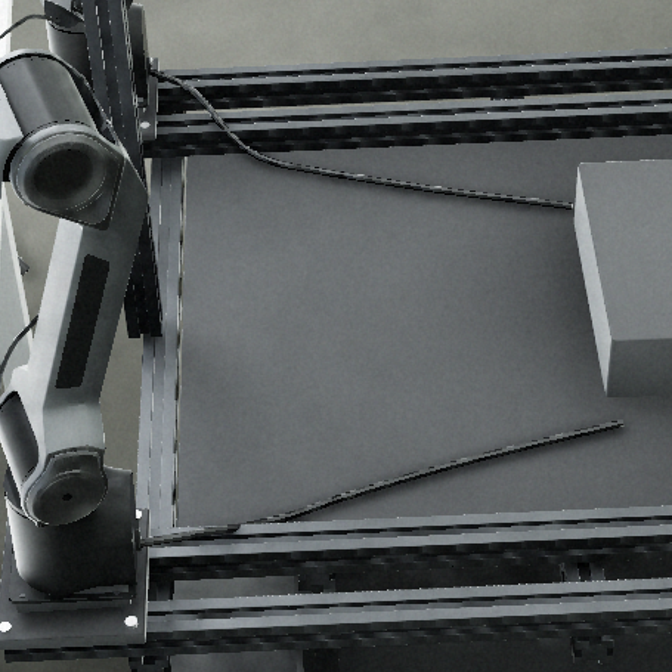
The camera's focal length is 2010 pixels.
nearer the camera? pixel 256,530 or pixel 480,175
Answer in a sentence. Of pixel 256,530 and pixel 480,175, the shallower in depth is pixel 256,530.
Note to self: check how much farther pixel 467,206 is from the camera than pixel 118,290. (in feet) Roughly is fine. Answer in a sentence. Pixel 467,206 is farther from the camera than pixel 118,290 by 2 ft.
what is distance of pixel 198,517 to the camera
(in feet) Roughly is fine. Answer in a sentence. In camera coordinates, pixel 198,517 has a depth of 5 ft.
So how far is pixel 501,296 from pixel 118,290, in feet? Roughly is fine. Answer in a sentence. Pixel 501,296 and pixel 118,290 are 2 ft apart.
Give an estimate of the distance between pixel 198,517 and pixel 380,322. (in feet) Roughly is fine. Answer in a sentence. Going straight from pixel 198,517 to pixel 380,322 covers 1 ft.
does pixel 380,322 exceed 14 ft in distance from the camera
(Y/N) N.
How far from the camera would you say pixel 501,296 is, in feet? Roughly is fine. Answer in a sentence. Measured from the camera, pixel 501,296 is 6 ft away.
